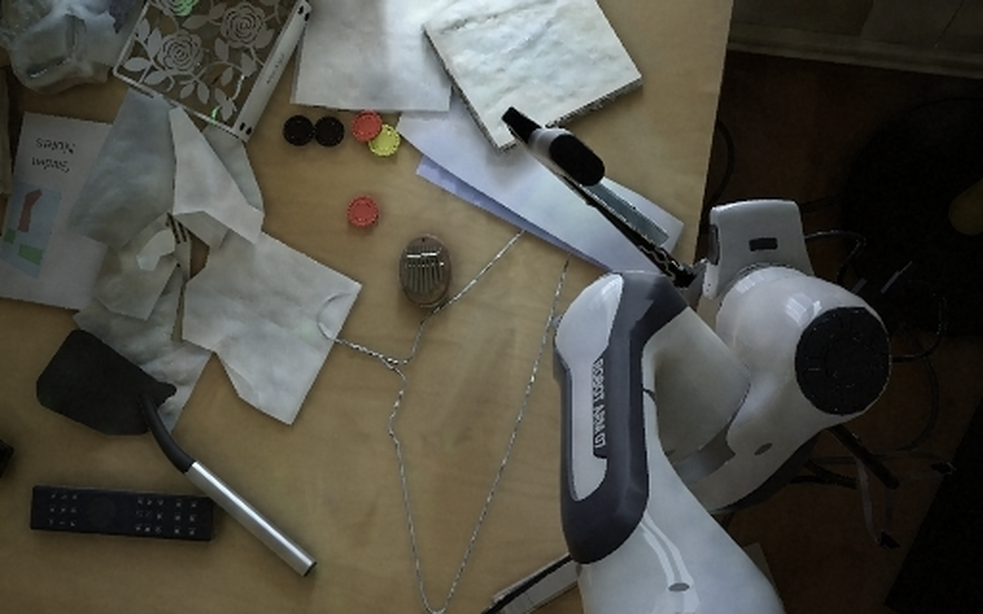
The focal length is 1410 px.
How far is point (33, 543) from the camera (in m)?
1.46
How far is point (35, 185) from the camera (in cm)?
148.7
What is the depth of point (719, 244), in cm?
102.2
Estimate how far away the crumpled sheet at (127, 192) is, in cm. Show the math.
True span ≈ 15.5 cm
Opposite edges: (104, 243), (169, 105)
Apparent span = √((169 - 104)² + (243 - 105)²) = 153 px
Depth = focal length · true span / apparent span = 1410 · 15.5 / 153 = 142.8 cm
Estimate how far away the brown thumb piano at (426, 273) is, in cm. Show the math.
True span ≈ 7.3 cm
Opposite edges: (426, 234), (426, 306)
Apparent span = 306 - 234 = 72 px
Depth = focal length · true span / apparent span = 1410 · 7.3 / 72 = 143.0 cm
